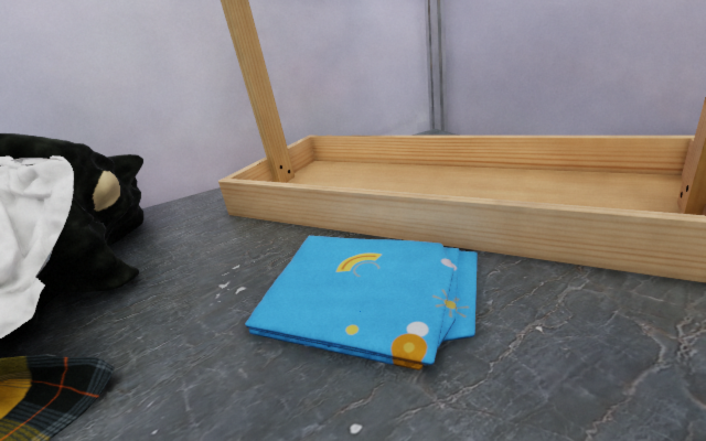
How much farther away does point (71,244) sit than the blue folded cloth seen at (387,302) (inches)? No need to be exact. 2 in.
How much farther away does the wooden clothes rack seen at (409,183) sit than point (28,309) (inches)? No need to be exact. 11 in.
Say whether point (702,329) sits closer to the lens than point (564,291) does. Yes.
